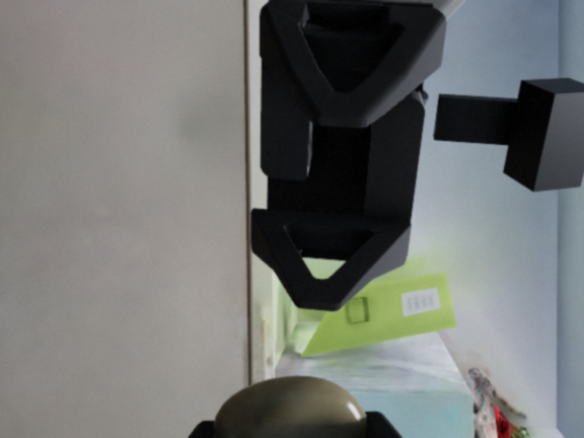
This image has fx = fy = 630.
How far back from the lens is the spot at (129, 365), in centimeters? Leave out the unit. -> 90.5
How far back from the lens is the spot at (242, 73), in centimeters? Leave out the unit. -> 87.3
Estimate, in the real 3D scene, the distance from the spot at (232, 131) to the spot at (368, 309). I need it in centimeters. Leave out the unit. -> 40.3
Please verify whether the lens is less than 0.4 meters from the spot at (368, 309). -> nope
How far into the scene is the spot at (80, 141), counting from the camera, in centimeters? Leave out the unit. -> 89.5
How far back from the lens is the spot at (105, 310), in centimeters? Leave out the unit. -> 90.4
